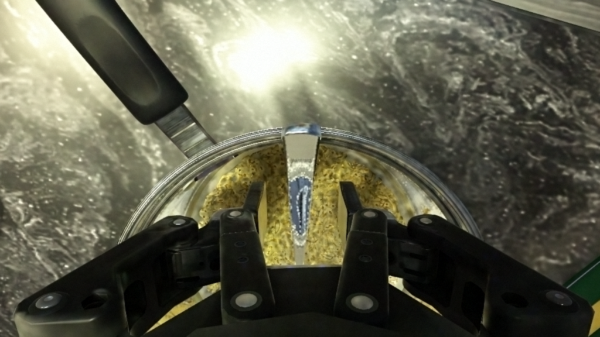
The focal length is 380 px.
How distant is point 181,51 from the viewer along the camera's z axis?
248 millimetres

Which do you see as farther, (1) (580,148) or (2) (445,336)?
(1) (580,148)

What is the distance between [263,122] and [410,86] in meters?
0.10

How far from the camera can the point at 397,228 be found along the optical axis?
0.14m

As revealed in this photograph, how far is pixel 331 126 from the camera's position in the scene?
257 millimetres

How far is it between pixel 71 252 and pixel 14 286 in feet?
0.16

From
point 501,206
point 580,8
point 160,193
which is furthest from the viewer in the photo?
point 580,8

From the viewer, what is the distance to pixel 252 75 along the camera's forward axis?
0.823 feet

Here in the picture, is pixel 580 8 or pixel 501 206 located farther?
pixel 580 8

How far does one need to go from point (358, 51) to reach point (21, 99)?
22.3 centimetres

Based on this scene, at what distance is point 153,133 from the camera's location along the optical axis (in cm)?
25.7

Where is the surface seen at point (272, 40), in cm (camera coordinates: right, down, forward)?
(-1.8, -8.2, 24.7)

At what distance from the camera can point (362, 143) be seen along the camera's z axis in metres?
0.16

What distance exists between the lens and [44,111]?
0.25m

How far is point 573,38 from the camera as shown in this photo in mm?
248

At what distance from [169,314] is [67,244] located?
4.17 inches

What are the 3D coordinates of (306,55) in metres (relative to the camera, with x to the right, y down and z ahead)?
(0.004, -0.073, 0.249)
